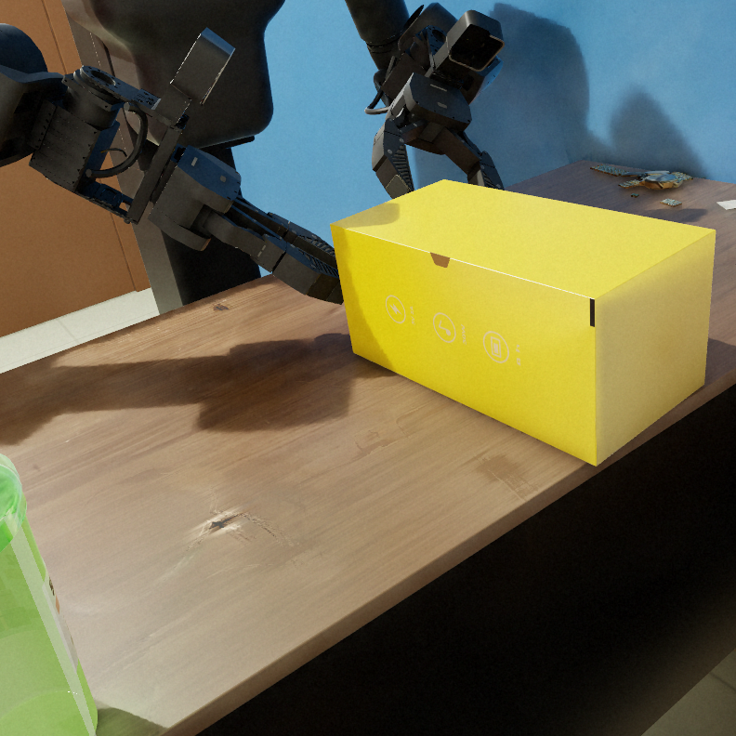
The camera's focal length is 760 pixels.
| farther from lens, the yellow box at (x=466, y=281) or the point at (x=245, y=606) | The yellow box at (x=466, y=281). |
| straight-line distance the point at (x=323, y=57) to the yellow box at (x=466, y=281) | 51.0 inches. |
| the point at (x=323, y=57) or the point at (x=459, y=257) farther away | The point at (x=323, y=57). |
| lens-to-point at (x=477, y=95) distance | 37.4 inches. |
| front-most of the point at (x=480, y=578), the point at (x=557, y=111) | The point at (x=480, y=578). |
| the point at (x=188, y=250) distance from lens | 48.9 inches. |
